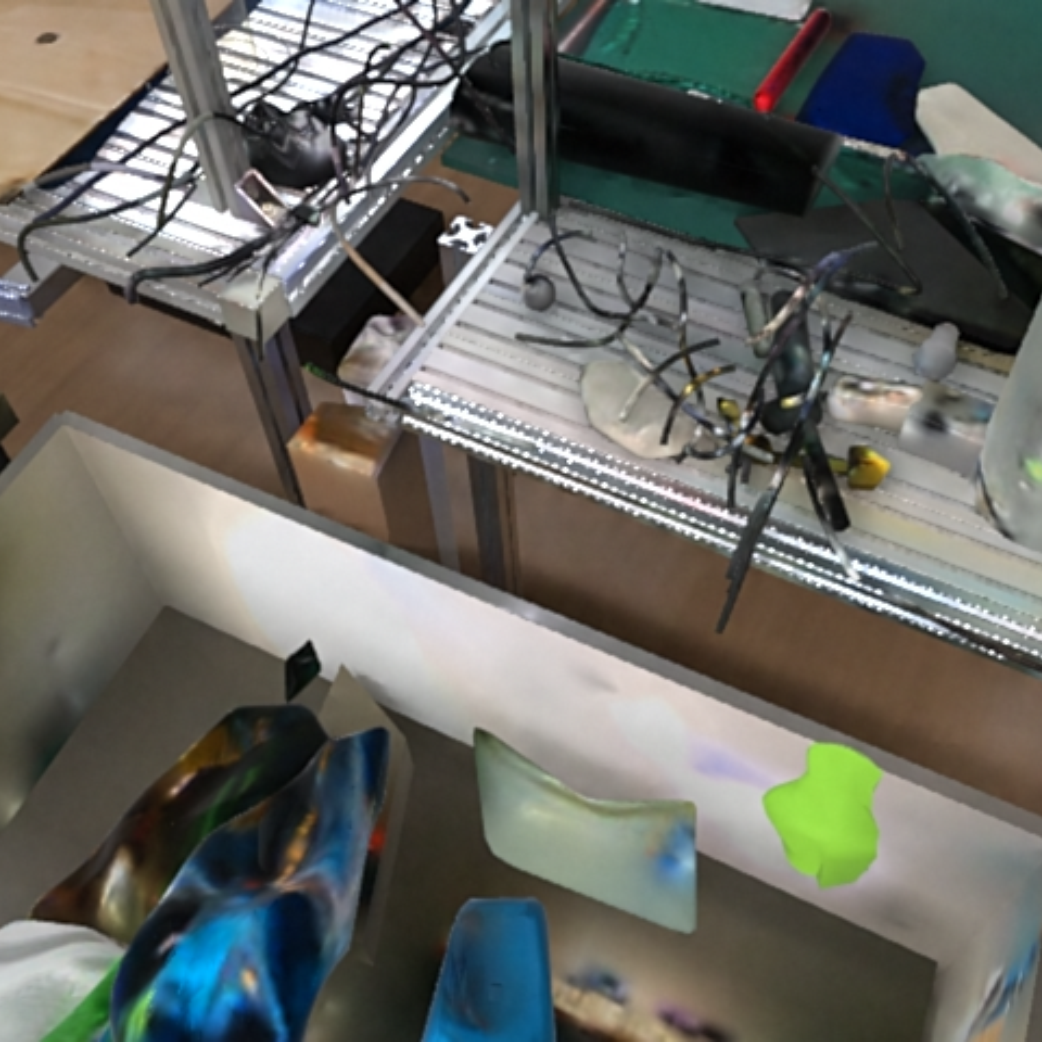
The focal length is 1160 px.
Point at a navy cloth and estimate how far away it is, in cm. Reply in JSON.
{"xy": [884, 92], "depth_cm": 118.3}
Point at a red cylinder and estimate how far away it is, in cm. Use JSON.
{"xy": [769, 85], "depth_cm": 117.4}
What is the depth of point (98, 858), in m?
1.059
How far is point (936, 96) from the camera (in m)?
1.173
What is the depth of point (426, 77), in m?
1.181
